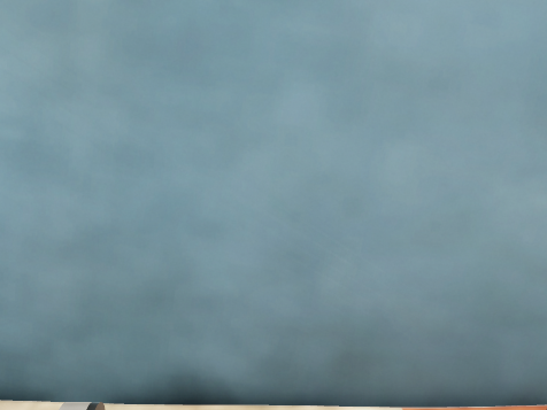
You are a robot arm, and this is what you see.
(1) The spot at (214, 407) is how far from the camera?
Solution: 6.1 inches or so.
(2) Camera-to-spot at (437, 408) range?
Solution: It's about 6.2 inches away.
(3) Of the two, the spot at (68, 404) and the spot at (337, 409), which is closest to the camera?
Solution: The spot at (68, 404) is closer.
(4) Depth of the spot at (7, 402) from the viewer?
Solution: 6.1 inches, roughly.
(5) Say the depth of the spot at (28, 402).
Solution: 6.1 inches or so.
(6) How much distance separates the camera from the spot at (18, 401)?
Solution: Estimated at 6.1 inches.
